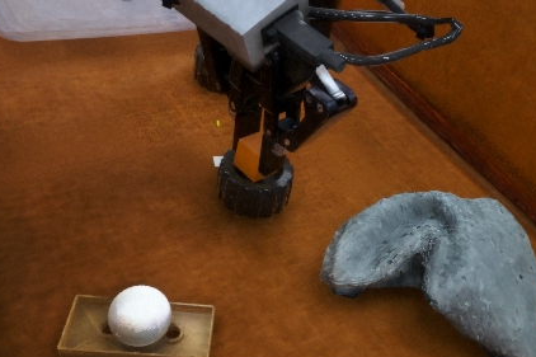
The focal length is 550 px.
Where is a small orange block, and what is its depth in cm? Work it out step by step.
Pixel: (247, 148)
Edges: (248, 135), (249, 179)
Span in pixels = √((249 - 248)² + (179 - 135)²) = 44 px
Real span ≈ 3.3 cm
Depth = focal length · real span / span in pixels = 550 · 3.3 / 44 = 41.2 cm
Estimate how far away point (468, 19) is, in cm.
51.7
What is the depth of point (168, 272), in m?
0.39
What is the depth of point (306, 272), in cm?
41.5
